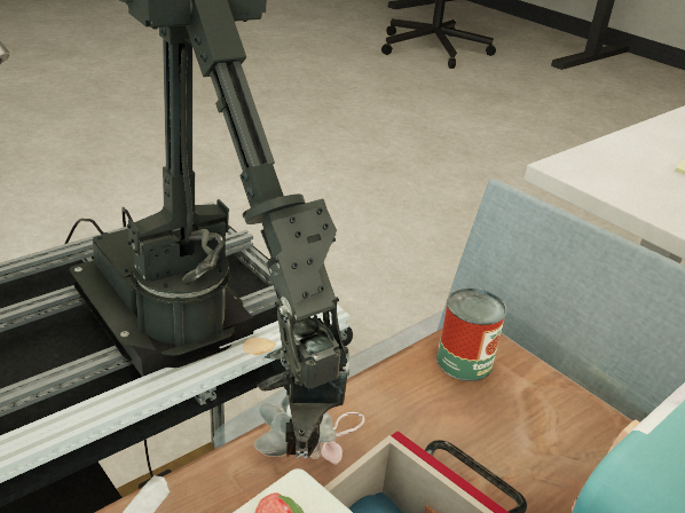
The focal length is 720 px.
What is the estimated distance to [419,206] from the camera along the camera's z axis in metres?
2.482

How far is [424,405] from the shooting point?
750 millimetres

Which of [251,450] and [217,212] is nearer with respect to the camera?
[251,450]

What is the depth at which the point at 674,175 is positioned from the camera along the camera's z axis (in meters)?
1.127

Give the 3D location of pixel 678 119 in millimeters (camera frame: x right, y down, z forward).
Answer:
(620, -252, 1333)

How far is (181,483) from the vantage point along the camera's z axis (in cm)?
64.7

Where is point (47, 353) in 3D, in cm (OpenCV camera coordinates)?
(-33.9, 11.1, 82.5)

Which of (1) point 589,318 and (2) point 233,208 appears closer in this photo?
(1) point 589,318

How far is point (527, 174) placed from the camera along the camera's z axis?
3.709 feet

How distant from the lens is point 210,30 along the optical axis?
55.0cm

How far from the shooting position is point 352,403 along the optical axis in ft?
2.447

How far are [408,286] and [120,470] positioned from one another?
3.126 feet

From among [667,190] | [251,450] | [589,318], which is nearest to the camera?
[251,450]

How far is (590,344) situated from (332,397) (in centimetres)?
36.3

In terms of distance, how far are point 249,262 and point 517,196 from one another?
37.3 cm

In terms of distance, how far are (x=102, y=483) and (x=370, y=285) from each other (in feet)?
4.173

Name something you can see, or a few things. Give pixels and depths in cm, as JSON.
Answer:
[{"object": "tall can", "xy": [480, 308], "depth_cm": 77.0}]

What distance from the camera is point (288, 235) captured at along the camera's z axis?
538 millimetres
